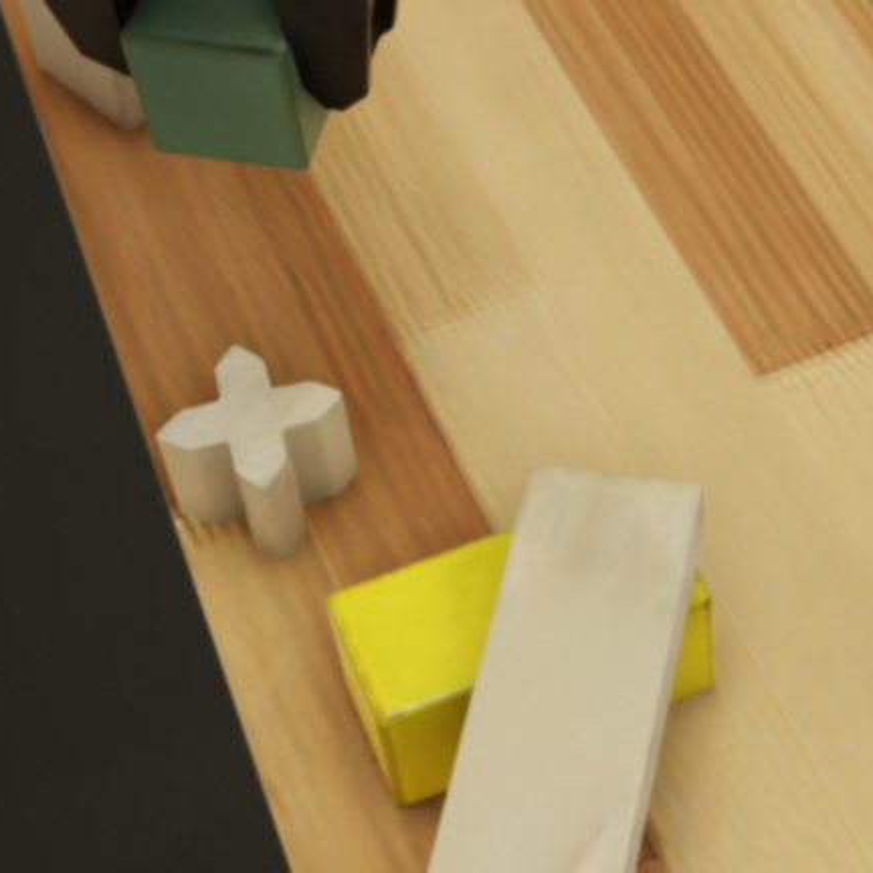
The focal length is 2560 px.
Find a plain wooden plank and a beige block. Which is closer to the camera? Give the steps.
Plain wooden plank: pixel (572, 587), depth ≈ 41.7 cm
Beige block: pixel (306, 429), depth ≈ 46.6 cm
Compare the depths: 41.7 < 46.6
Answer: plain wooden plank
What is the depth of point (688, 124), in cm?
53.8
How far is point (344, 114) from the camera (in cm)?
54.3
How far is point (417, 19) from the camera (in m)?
0.560
